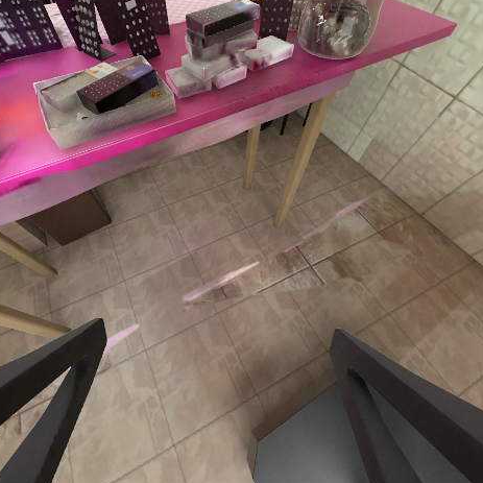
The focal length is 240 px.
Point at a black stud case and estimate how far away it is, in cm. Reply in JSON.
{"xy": [236, 16], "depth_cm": 37.2}
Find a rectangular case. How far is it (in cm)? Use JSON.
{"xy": [69, 100], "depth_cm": 35.3}
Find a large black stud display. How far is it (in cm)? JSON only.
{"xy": [7, 27], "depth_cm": 46.2}
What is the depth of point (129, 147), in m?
0.37
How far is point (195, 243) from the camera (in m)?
1.43
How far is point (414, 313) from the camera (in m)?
1.21
